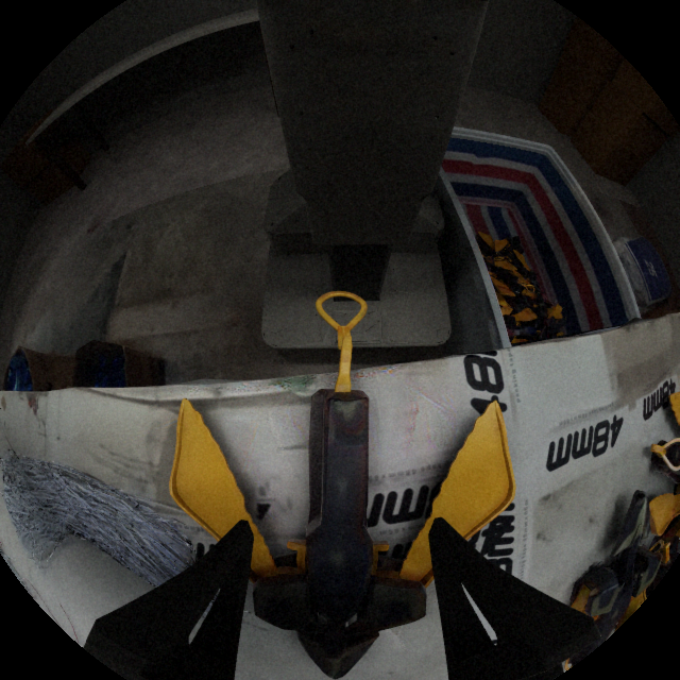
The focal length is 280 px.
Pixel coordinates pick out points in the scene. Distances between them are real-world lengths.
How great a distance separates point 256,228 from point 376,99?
39.12 inches

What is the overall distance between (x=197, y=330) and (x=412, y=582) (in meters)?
1.046

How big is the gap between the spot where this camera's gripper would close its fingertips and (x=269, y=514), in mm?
73

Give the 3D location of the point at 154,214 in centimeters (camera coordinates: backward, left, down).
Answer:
(-114.5, 99.5, -67.6)

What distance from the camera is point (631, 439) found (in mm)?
140

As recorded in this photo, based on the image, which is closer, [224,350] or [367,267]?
[367,267]

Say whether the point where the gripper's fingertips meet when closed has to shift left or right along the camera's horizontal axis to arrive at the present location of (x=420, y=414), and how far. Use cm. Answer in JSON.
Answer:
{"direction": "right", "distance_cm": 4.8}

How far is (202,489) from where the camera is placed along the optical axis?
132 mm

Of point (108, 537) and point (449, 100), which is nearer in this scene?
point (108, 537)

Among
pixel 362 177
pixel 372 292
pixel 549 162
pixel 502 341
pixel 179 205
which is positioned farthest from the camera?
pixel 179 205

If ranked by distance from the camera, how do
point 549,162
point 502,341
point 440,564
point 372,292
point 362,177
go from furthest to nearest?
point 549,162
point 372,292
point 502,341
point 362,177
point 440,564

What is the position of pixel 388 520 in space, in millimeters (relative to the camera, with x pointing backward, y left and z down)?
(-141, -29, 109)

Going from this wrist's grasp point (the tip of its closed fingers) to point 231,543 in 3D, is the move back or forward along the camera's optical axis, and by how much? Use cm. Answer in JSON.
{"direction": "back", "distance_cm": 1.9}

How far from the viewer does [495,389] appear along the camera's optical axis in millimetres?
160

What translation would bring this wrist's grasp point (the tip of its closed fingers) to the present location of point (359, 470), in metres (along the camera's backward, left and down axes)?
(-0.028, -0.009, -0.017)

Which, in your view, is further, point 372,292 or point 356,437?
point 372,292

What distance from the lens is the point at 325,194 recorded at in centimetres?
32.8

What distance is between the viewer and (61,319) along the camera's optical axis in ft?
3.300

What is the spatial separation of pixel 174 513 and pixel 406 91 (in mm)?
396

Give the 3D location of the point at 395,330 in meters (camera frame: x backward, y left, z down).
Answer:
(-0.691, -0.141, -0.023)

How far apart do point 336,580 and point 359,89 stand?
364mm

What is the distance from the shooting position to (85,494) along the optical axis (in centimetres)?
12.8

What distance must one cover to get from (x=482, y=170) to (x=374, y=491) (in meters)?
1.184

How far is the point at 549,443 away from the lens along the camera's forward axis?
0.485 ft

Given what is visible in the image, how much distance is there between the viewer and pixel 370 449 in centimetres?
15.3

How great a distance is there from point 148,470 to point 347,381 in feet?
0.520

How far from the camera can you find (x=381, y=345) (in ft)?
2.231
